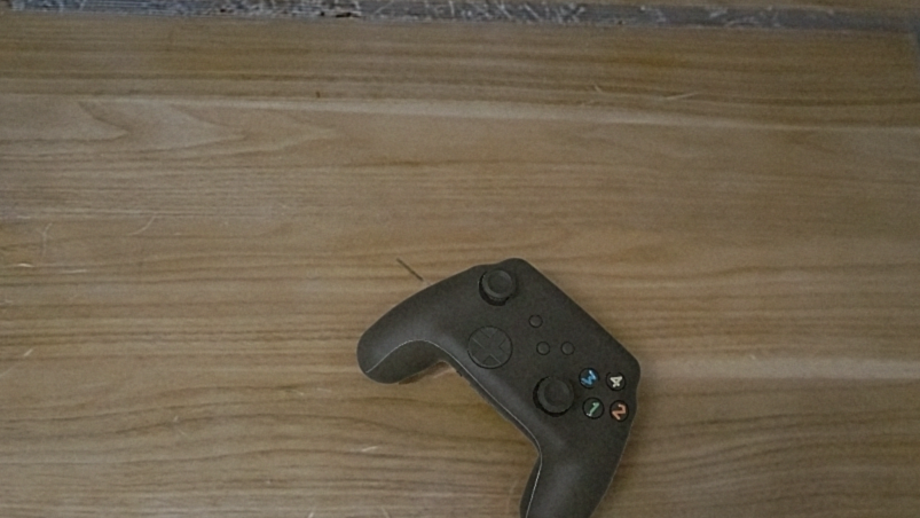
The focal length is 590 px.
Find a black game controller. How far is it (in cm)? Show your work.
Location: (579, 413)
Edge pixels: (422, 288), (612, 478)
Span in the image = sqrt((612 - 422)**2 + (478 - 288)**2) = 269 px
Real span ~ 13.9 cm
Depth = focal length * real span / span in the image = 590 * 13.9 / 269 = 30.5 cm
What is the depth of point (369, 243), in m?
0.366
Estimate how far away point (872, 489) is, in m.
0.345
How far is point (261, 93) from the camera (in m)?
0.390
